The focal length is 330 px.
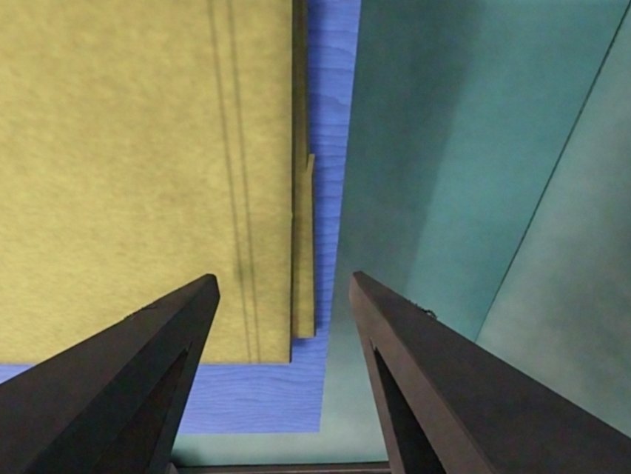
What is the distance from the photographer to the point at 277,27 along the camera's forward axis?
74 mm

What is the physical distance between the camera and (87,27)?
70 mm

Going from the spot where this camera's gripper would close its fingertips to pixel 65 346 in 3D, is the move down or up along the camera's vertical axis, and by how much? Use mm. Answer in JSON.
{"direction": "down", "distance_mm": 33}

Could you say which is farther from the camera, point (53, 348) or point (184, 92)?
point (53, 348)

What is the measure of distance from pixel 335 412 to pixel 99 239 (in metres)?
0.307

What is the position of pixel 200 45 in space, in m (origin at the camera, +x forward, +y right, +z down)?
(0.074, -0.027, -0.044)

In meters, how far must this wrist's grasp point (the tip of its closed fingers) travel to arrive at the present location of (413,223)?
0.122

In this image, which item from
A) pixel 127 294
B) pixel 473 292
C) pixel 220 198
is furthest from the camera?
pixel 473 292

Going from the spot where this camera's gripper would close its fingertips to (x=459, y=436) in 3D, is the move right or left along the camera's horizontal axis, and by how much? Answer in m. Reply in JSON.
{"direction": "right", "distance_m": 0.031}

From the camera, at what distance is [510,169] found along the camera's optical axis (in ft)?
0.618

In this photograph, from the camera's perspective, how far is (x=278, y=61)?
7.8cm

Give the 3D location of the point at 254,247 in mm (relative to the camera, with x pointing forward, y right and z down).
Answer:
(109, -21, 4)

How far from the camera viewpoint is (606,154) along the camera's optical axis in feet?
0.557

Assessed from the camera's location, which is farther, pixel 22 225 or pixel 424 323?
pixel 22 225

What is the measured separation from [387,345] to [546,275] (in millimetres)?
187

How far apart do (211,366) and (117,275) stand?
0.073 meters

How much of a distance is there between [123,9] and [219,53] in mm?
21

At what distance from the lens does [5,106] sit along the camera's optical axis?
7.8cm

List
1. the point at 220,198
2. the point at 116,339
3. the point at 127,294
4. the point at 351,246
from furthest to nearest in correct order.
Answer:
the point at 351,246, the point at 127,294, the point at 220,198, the point at 116,339

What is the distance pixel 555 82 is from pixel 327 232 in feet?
0.452

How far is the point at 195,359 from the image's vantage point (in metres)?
0.091

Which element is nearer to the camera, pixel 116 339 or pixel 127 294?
pixel 116 339

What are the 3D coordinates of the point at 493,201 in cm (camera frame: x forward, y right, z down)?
(20.0, 10.4, -2.1)

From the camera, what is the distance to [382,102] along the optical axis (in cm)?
16.2

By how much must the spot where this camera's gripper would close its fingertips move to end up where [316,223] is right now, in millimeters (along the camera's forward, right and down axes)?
(8, 11, -18)

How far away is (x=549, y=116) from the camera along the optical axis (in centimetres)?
17.2

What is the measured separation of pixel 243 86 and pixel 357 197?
12.0cm
